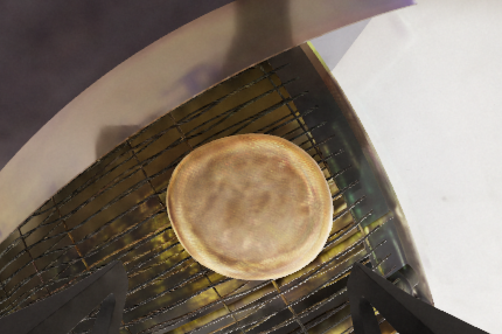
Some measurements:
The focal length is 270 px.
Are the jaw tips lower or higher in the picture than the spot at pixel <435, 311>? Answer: higher
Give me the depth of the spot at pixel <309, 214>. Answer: 174 millimeters
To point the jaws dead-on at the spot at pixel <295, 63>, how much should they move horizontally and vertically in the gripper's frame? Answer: 43 millimeters right / 81 millimeters up
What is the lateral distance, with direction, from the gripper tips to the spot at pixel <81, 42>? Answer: 65 millimeters left
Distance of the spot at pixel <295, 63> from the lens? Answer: 190 millimeters
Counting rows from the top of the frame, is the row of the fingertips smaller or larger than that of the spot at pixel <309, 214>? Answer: larger
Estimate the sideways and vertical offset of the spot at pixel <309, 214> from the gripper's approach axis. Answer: 48 millimeters right / 13 millimeters down
